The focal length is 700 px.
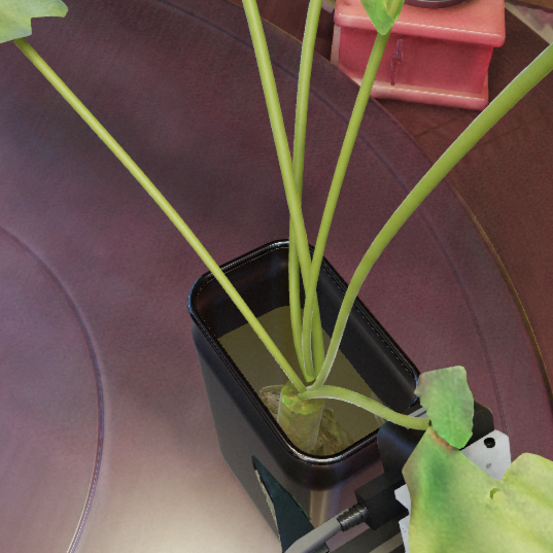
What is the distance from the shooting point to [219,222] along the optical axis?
60.9cm

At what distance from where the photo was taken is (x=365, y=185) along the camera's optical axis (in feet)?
2.075

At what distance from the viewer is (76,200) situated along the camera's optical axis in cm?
62.3

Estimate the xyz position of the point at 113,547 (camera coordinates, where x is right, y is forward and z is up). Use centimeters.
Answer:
(-10.7, 45.1, -17.9)

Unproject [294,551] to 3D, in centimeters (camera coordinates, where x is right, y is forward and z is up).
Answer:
(0.6, 24.2, -10.0)

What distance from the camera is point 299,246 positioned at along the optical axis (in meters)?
0.325

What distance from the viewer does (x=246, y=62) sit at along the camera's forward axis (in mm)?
721

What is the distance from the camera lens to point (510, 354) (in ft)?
1.743

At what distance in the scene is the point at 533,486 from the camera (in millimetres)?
209

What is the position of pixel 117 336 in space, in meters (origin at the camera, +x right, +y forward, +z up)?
(-0.117, 0.546, -0.048)

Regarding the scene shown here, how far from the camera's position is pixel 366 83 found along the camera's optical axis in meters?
0.254

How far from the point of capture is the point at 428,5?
27.89 inches
